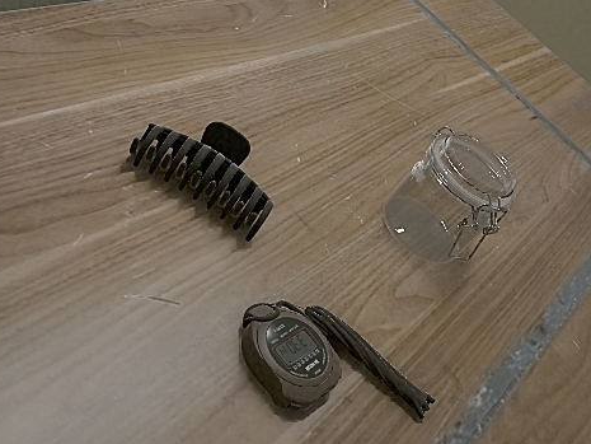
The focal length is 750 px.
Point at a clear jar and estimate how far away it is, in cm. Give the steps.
Position in the image: (463, 166)
Opposite edges: (412, 253), (494, 146)
Apparent size = sqrt((494 - 412)^2 + (253 - 146)^2) = 135 px
True size: about 11.2 cm
Distance = focal length * true size / apparent size = 750 * 11.2 / 135 = 62.2 cm
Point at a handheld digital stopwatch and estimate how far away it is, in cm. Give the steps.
Position in the image: (299, 350)
Opposite edges: (263, 322), (320, 397)
Apparent size = sqrt((320 - 263)^2 + (397 - 322)^2) = 94 px
True size: about 5.9 cm
Distance = focal length * true size / apparent size = 750 * 5.9 / 94 = 47.1 cm
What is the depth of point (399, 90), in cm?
81.9
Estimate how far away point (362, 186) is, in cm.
66.7
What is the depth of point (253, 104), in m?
0.673
